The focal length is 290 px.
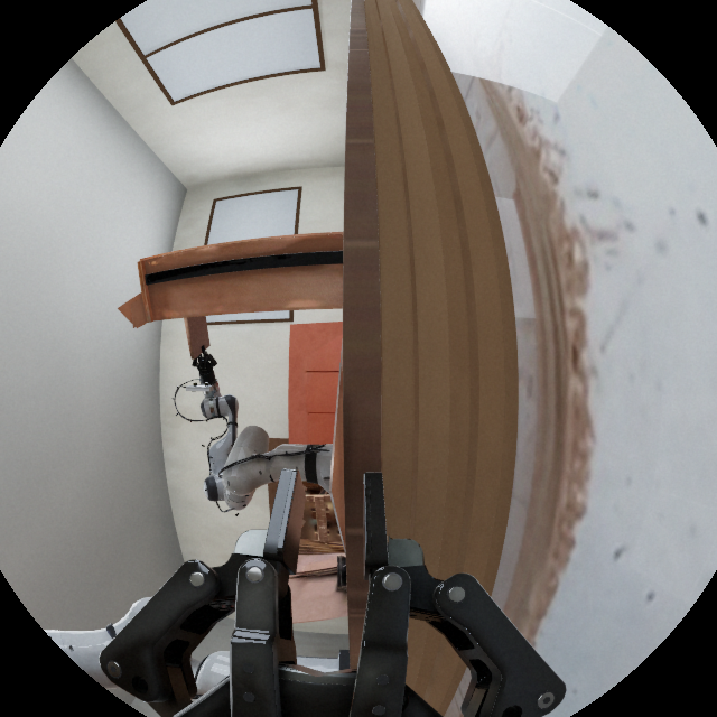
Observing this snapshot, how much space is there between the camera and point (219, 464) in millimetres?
1042

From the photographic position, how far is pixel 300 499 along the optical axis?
10.3 cm

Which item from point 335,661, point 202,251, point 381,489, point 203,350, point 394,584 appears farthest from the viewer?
point 203,350

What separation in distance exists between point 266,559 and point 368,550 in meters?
0.033

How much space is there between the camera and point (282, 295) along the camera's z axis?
0.661m

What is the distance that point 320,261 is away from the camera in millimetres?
619

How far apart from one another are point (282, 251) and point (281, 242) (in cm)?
2.1

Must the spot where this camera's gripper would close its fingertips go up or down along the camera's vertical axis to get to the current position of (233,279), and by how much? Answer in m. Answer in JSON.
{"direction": "up", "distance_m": 0.245}

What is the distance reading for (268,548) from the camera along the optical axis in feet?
0.242

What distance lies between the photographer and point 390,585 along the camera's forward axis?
6.2 centimetres

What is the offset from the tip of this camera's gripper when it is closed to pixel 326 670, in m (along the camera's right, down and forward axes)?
(-0.038, 0.427, 0.140)

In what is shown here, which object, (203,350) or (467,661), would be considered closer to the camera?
(467,661)

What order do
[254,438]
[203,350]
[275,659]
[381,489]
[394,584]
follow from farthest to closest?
[203,350] → [254,438] → [381,489] → [394,584] → [275,659]

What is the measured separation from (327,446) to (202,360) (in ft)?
2.613

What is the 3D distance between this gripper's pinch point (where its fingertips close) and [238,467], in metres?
0.725

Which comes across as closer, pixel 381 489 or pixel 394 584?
pixel 394 584

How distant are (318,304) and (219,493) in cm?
80.9

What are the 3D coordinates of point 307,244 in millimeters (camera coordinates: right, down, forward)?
(-116, -259, 613)

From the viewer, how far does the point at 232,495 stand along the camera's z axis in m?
0.821

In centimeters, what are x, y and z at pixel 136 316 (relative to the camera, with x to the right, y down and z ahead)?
(-60.9, -11.5, 61.6)

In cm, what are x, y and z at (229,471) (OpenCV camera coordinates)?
(-35.8, 31.1, 69.7)

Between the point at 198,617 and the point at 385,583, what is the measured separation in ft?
0.231

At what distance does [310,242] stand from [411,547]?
63.7cm

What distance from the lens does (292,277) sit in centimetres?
64.3

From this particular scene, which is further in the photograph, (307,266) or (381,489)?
(307,266)

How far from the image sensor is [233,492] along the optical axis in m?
0.691

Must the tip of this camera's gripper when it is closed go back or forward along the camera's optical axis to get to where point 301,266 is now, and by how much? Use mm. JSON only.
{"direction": "forward", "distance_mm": 525}
